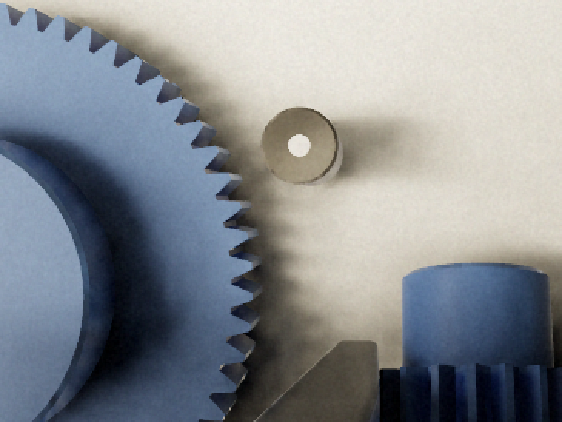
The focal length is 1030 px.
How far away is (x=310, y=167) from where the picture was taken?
10.1 centimetres

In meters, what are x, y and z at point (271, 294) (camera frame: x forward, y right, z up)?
(0.121, -0.001, -0.010)

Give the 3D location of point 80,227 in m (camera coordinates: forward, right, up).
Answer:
(0.104, -0.020, -0.002)

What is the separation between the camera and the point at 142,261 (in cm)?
11.2

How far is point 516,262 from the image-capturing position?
0.118 meters

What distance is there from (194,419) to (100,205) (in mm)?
25

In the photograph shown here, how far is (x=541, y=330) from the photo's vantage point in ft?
0.336

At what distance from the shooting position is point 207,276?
111 mm

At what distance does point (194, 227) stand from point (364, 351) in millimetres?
23

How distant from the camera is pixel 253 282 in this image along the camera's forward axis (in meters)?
0.120

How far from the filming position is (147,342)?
11.2 centimetres

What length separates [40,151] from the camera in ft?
0.370

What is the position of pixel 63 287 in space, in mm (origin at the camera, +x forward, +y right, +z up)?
(102, -21, -7)

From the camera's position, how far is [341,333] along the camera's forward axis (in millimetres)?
120
